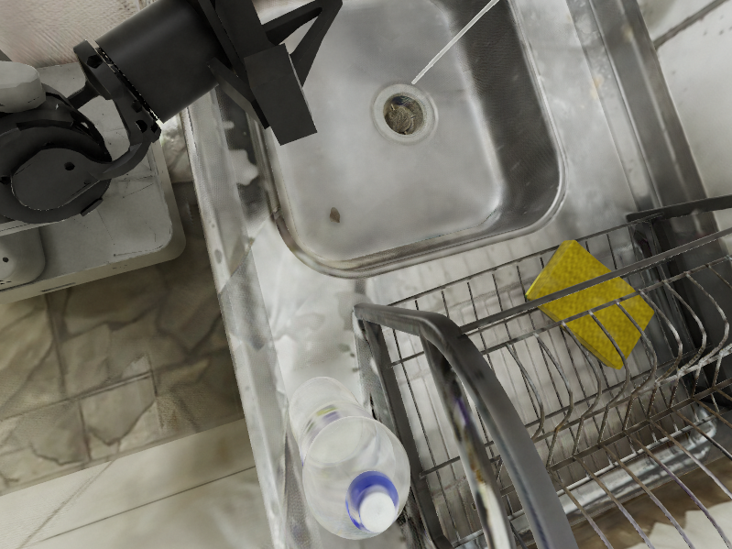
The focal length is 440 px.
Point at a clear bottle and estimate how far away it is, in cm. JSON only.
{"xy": [337, 450], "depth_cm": 23.9}
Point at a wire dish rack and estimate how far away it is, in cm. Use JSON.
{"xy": [540, 509], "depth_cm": 19.1}
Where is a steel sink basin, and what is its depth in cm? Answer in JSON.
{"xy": [486, 59], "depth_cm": 61.8}
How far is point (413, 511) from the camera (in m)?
0.428
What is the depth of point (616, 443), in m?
0.482
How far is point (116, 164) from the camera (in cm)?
24.5
